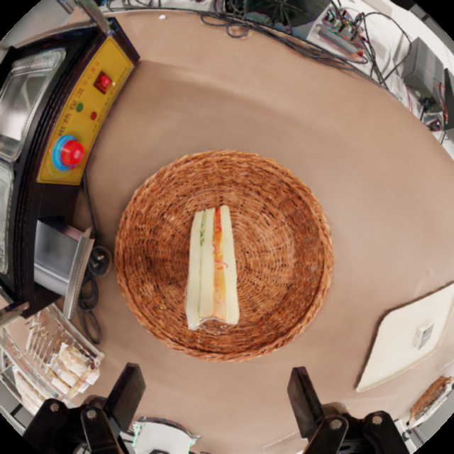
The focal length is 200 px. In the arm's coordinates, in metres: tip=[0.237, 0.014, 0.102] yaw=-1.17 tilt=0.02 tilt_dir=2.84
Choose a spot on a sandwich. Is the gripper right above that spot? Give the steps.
Sandwich: pixel (211, 274)
Going straight down, the gripper lands at: (220, 308)
Error right in the image ≈ -0.010 m
Error up in the image ≈ 0.027 m
Image right, in the arm's axes = (cos(yaw), sin(yaw)) = (cos(-1.17), sin(-1.17)) = (0.390, -0.921)
Image up, in the arm's axes = (-sin(yaw), cos(yaw)) = (0.921, 0.390)
Move = error right * image right + error up * image up = -0.010 * (0.390, -0.921) + 0.027 * (0.921, 0.390) = (0.021, 0.020) m
Goal = tip + move = (0.237, 0.014) + (0.021, 0.020) = (0.258, 0.034) m
Distance to move = sqrt(0.021^2 + 0.020^2) = 0.029 m
Lined up (within 0.02 m)? 0.029 >= 0.02, so no
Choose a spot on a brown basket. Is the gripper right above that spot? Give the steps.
Brown basket: pixel (233, 159)
Going straight down, the gripper lands at: (220, 308)
Error right in the image ≈ 0.012 m
Error up in the image ≈ 0.150 m
Image right, in the arm's axes = (cos(yaw), sin(yaw)) = (cos(-1.17), sin(-1.17)) = (0.390, -0.921)
Image up, in the arm's axes = (-sin(yaw), cos(yaw)) = (0.921, 0.390)
Move = error right * image right + error up * image up = 0.012 * (0.390, -0.921) + 0.150 * (0.921, 0.390) = (0.143, 0.047) m
Goal = tip + move = (0.237, 0.014) + (0.143, 0.047) = (0.380, 0.061) m
Distance to move = sqrt(0.143^2 + 0.047^2) = 0.151 m
Lined up (within 0.02 m)? 0.151 >= 0.02, so no
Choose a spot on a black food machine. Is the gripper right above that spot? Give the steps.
Black food machine: pixel (56, 150)
Going straight down, the gripper lands at: (220, 308)
Error right in the image ≈ -0.224 m
Error up in the image ≈ 0.177 m
Image right, in the arm's axes = (cos(yaw), sin(yaw)) = (cos(-1.17), sin(-1.17)) = (0.390, -0.921)
Image up, in the arm's axes = (-sin(yaw), cos(yaw)) = (0.921, 0.390)
Move = error right * image right + error up * image up = -0.224 * (0.390, -0.921) + 0.177 * (0.921, 0.390) = (0.076, 0.275) m
Goal = tip + move = (0.237, 0.014) + (0.076, 0.275) = (0.313, 0.289) m
Distance to move = sqrt(0.076^2 + 0.275^2) = 0.285 m
Lined up (within 0.02 m)? 0.285 >= 0.02, so no
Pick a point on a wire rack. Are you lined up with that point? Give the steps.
Wire rack: pixel (79, 383)
Going straight down, the gripper lands at: (220, 308)
Error right in the image ≈ -0.269 m
Error up in the image ≈ -0.219 m
Image right, in the arm's axes = (cos(yaw), sin(yaw)) = (cos(-1.17), sin(-1.17)) = (0.390, -0.921)
Image up, in the arm's axes = (-sin(yaw), cos(yaw)) = (0.921, 0.390)
Move = error right * image right + error up * image up = -0.269 * (0.390, -0.921) + (-0.219) * (0.921, 0.390) = (-0.307, 0.162) m
Goal = tip + move = (0.237, 0.014) + (-0.307, 0.162) = (-0.070, 0.176) m
Distance to move = sqrt((-0.307)^2 + 0.162^2) = 0.347 m
Lined up (within 0.02 m)? 0.347 >= 0.02, so no
